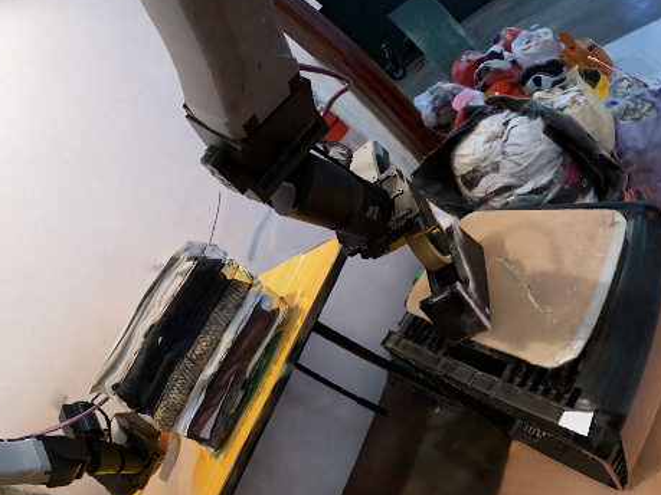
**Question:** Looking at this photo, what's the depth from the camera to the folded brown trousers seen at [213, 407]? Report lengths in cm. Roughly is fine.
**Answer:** 36

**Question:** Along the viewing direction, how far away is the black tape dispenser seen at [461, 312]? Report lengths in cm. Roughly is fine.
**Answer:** 34

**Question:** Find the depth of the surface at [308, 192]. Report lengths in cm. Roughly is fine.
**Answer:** 23

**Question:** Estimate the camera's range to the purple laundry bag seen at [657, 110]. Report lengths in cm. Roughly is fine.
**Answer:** 49

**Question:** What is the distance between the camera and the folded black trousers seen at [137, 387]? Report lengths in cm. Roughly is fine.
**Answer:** 32

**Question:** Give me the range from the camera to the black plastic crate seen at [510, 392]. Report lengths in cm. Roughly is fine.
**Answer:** 27

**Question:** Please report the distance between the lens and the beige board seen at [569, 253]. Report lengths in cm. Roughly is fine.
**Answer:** 31

